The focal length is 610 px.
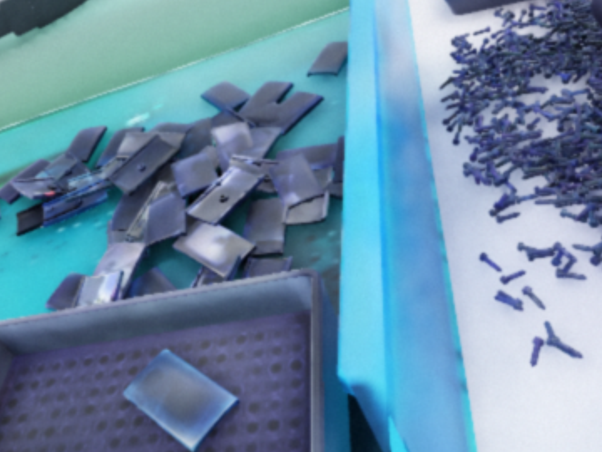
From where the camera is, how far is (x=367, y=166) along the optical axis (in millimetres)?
159

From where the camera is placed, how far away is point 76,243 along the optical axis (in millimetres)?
236

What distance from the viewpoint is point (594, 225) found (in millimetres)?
164

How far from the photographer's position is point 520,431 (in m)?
0.132

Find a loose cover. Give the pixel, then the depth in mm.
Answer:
[198,399], 143 mm

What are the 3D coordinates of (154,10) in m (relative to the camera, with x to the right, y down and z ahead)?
(-0.099, -0.146, 0.407)

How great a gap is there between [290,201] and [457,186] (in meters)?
0.057

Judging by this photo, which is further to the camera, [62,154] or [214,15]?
[214,15]

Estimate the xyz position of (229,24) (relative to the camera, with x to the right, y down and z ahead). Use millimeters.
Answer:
(-42, -119, 356)

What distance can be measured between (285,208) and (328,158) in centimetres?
2.9

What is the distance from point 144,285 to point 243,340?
61mm

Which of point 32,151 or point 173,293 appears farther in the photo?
point 32,151

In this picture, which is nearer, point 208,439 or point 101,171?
point 208,439

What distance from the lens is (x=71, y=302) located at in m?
0.203

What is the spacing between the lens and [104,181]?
10.12 inches

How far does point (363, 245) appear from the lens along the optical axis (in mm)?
139

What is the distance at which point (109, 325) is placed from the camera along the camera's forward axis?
16.5 centimetres
